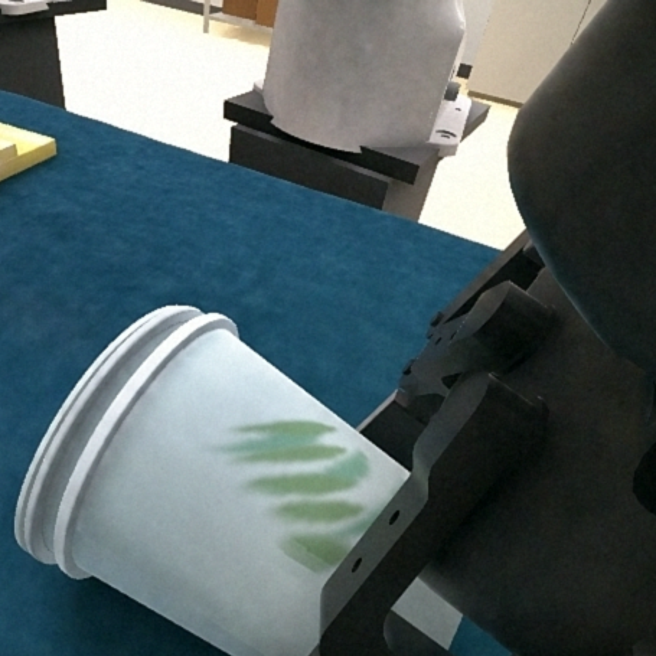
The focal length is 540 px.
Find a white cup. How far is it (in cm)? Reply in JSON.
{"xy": [216, 460], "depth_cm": 11.1}
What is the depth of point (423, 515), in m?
0.07
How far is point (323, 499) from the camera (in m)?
0.11
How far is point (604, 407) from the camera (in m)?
0.06
